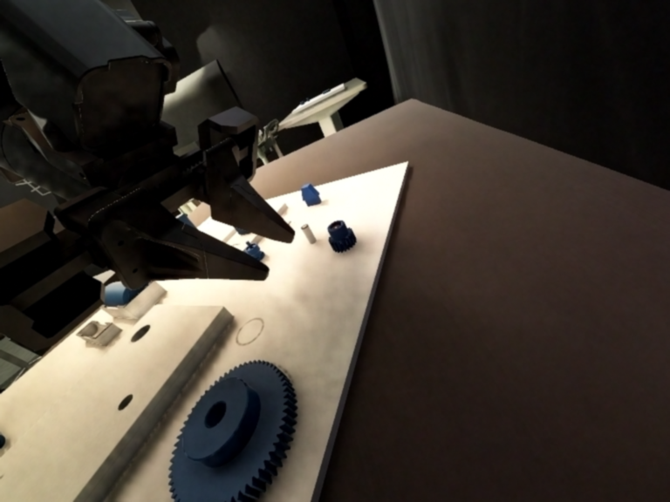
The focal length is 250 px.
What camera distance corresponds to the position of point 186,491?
10.3 cm

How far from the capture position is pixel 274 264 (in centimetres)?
24.1

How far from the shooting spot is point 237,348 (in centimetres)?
17.1

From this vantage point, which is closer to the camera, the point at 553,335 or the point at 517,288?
the point at 553,335

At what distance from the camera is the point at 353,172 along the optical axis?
1.223ft

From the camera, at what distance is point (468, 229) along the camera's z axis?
0.18m

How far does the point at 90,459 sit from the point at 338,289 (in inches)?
6.35

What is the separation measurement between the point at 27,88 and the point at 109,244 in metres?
0.07

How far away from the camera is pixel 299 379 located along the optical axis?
0.13 m

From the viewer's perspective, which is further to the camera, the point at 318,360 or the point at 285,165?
the point at 285,165

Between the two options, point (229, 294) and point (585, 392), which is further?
point (229, 294)

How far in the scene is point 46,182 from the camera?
140 mm

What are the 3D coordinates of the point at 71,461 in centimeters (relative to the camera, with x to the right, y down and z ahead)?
(-14.3, 11.4, 13.5)

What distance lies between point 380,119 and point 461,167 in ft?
1.28

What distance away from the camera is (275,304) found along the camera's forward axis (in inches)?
7.56

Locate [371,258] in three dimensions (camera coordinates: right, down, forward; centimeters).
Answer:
(2.7, 0.6, 18.9)

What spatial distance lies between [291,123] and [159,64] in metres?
1.59

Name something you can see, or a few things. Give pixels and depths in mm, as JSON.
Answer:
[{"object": "small blue gear", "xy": [344, 238], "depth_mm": 206}, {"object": "large blue gear", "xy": [226, 417], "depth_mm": 110}]
